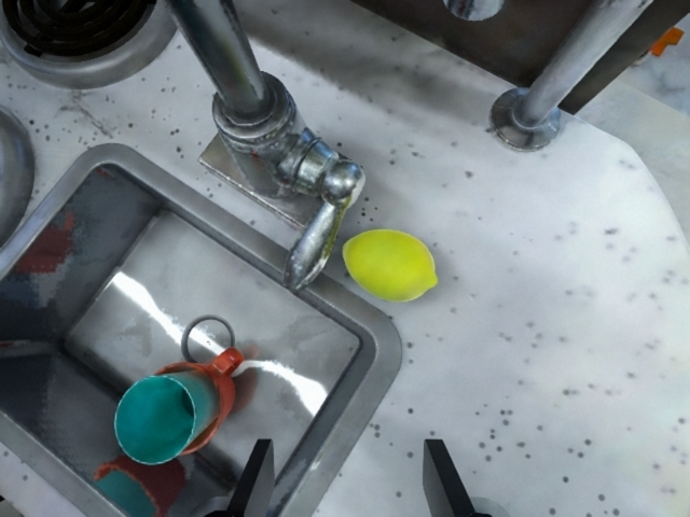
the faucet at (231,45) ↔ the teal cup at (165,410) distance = 23.7 cm.
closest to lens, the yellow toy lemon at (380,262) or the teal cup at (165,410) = The yellow toy lemon.
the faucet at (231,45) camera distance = 10.7 cm.
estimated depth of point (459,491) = 10.7 cm.
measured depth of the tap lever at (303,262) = 17.2 cm.
